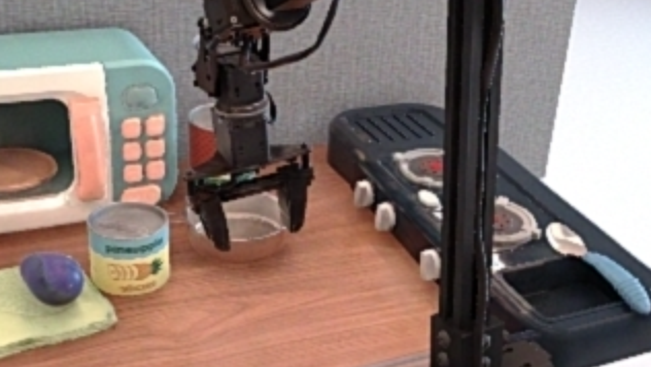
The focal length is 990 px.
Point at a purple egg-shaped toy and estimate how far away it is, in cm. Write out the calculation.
Position in the image: (62, 289)
Edge pixels: (22, 279), (83, 279)
Apparent size = 83 - 22 = 61 px
True size: about 4.8 cm
Depth = focal length * true size / apparent size = 990 * 4.8 / 61 = 77.9 cm
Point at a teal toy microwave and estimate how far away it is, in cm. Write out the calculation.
Position in the image: (101, 104)
Edge pixels: (27, 33), (40, 228)
Apparent size = sqrt((40 - 27)^2 + (228 - 33)^2) = 195 px
True size: about 17.8 cm
Depth = focal length * true size / apparent size = 990 * 17.8 / 195 = 90.4 cm
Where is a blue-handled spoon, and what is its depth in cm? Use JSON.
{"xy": [557, 240], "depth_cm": 88.8}
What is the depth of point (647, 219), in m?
2.518
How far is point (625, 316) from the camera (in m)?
0.802
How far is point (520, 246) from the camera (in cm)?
88.8
